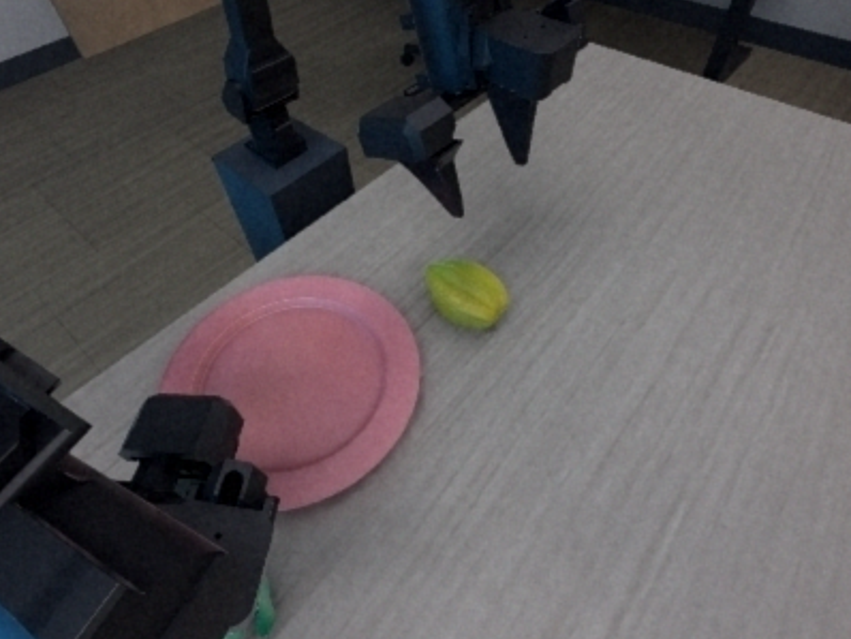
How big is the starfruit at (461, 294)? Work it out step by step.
Real span: about 7.7 cm
Opposite edges: (429, 294), (506, 294)
Span in the image = 506 - 429 = 77 px
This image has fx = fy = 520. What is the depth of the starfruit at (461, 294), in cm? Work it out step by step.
Depth = focal length * real span / span in the image = 520 * 7.7 / 77 = 52.0 cm
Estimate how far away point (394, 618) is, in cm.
37.6
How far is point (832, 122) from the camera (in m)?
0.730
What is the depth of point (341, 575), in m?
0.395
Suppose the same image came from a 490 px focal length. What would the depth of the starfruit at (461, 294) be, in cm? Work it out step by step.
Depth = focal length * real span / span in the image = 490 * 7.7 / 77 = 49.0 cm
